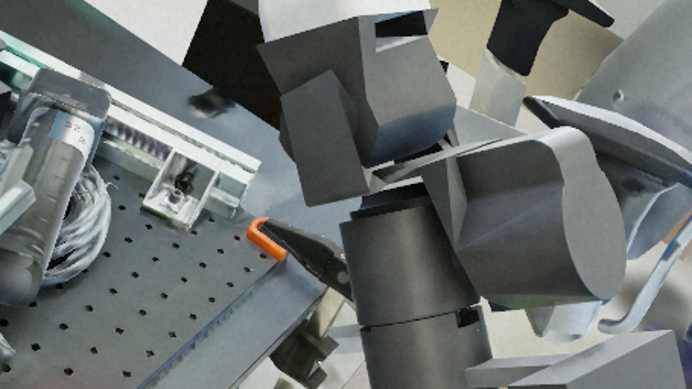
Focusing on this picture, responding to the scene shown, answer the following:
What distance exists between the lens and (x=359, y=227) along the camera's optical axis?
413mm

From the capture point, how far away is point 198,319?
0.656 metres

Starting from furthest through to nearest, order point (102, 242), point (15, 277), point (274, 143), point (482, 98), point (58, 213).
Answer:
point (482, 98), point (274, 143), point (102, 242), point (58, 213), point (15, 277)

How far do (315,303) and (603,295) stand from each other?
0.401 m

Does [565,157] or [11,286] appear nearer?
[565,157]

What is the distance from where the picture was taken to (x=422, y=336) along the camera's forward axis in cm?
40.3

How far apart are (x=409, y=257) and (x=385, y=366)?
1.93 inches

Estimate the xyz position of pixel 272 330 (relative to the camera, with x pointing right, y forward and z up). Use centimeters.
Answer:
(-5.3, 69.7, -9.9)

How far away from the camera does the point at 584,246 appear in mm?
364

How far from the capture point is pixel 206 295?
0.678 m

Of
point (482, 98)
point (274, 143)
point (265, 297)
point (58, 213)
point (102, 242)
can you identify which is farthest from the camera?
point (482, 98)

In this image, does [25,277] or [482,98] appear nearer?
[25,277]

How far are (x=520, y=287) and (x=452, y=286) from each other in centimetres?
4.2

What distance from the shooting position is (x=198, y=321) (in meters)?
0.655

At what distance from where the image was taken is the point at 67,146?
64.2 centimetres

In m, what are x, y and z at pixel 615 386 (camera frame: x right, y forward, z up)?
(0.101, 0.355, -0.072)

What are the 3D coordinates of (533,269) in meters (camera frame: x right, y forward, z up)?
(0.072, 0.366, -0.029)

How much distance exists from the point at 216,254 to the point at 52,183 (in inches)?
6.02

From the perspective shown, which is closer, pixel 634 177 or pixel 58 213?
pixel 58 213

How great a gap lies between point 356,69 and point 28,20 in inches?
23.28

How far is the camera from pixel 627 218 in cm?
127.9

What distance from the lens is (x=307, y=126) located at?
40.1 centimetres
